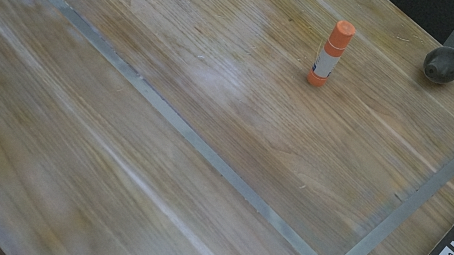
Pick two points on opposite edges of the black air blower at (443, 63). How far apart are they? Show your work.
Physical size ≈ 5.6 cm
Edge pixels: (438, 83), (449, 47)
Size in pixels = √((449 - 438)² + (83 - 47)²) = 38 px
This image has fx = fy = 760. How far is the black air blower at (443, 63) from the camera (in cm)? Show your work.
Depth = focal length × physical size / size in pixels = 760 × 5.6 / 38 = 112.0 cm
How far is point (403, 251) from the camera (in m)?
0.91
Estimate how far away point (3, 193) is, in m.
0.81
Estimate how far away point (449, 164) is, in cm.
101.7
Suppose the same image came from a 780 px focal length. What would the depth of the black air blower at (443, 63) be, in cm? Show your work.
Depth = focal length × physical size / size in pixels = 780 × 5.6 / 38 = 114.9 cm
